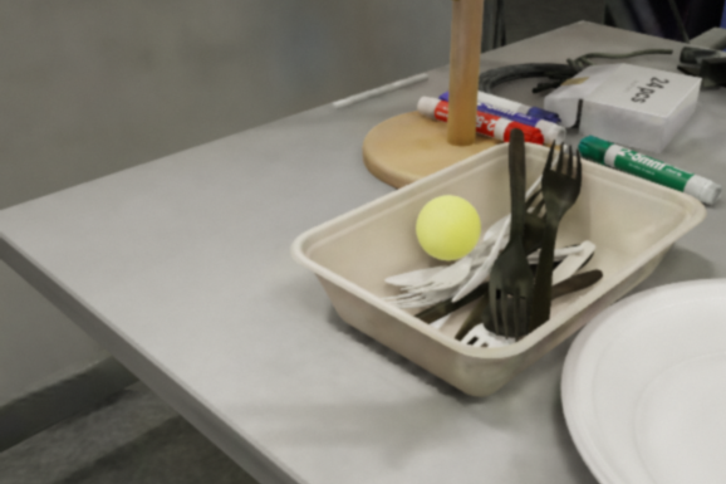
### From this vantage point, how far off is the yellow ball? I need it in centimeters. Format: JSON
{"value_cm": 46.6}

### i wonder if the yellow ball is wider than 2.2cm
Format: JSON
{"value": true}

### Tell me how far into the scene the white cardboard box sits, measured from the camera. I need it in centimeters. Format: JSON
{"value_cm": 68.1}

### What distance separates the white cardboard box seen at x=653, y=96 from the yellow ball seen at x=456, y=220? I need it in centimeters. Format: JSON
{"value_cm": 31.5}

